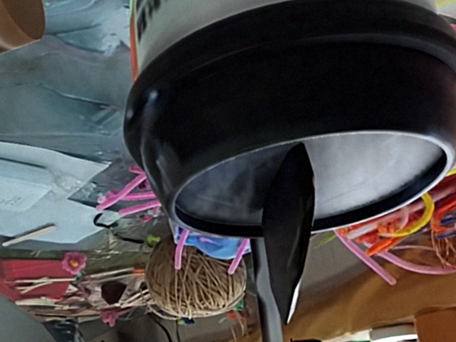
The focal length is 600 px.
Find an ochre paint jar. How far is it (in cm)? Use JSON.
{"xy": [441, 327], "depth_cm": 61.0}
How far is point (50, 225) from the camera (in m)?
0.698
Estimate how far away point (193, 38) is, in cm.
12.3
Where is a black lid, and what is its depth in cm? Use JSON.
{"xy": [272, 125], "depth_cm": 11.7}
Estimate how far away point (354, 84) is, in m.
0.116
